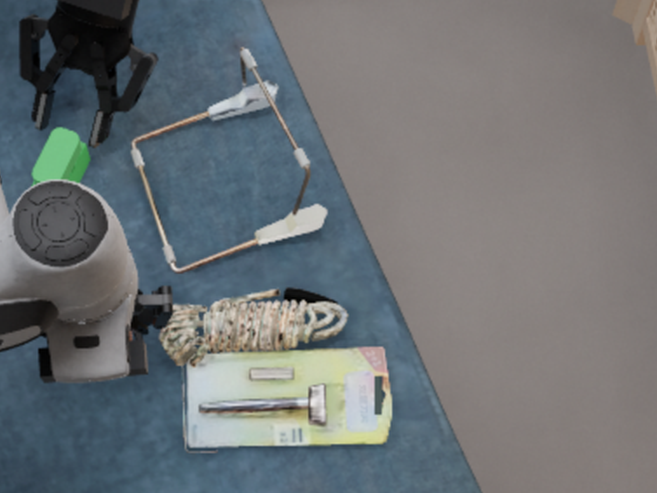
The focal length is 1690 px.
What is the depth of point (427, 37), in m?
2.53
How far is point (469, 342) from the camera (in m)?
2.39
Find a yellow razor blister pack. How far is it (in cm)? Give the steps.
Position in the image: (248, 385)
Opposite edges: (288, 350), (290, 445)
Size in pixels = sqrt((290 - 288)^2 + (445 - 350)^2) = 95 px
Real size ≈ 9.4 cm
Depth = focal length * real size / size in pixels = 1690 * 9.4 / 95 = 167.2 cm
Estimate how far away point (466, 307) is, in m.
2.40
